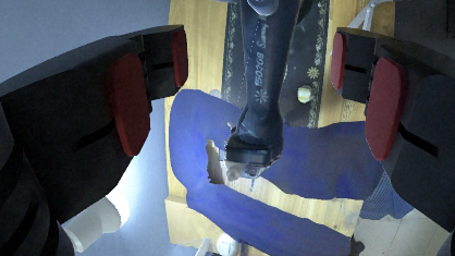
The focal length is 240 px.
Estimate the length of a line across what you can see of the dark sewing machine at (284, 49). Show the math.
Physical span ≈ 18.3 cm
Endpoints: (224, 51), (326, 49)
Span in pixels = √((326 − 224)² + (51 − 49)²) = 102 px
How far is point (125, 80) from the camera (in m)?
0.070
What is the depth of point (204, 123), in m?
0.448
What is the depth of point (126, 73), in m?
0.071
